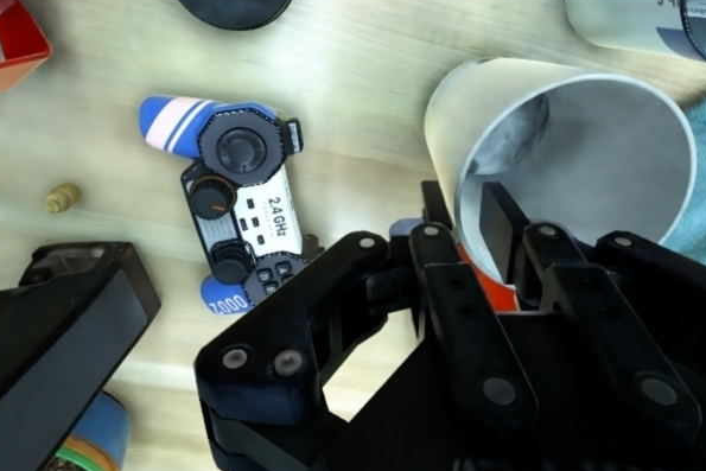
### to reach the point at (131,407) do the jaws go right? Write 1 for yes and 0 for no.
0

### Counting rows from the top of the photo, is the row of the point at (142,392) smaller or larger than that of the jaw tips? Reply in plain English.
The row number is larger for the point at (142,392).

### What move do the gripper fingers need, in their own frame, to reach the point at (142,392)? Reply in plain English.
Reaching the point at (142,392) means the fingers travel 224 millimeters to the left, 228 millimeters down and 104 millimeters forward.

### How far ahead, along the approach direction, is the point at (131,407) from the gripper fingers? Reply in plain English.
The forward distance from the fingertips along the gripper's axis to the point at (131,407) is 103 millimeters.

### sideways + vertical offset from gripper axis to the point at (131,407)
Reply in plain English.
The sideways and vertical offset from the gripper's axis to the point at (131,407) is 237 millimeters to the left and 245 millimeters down.

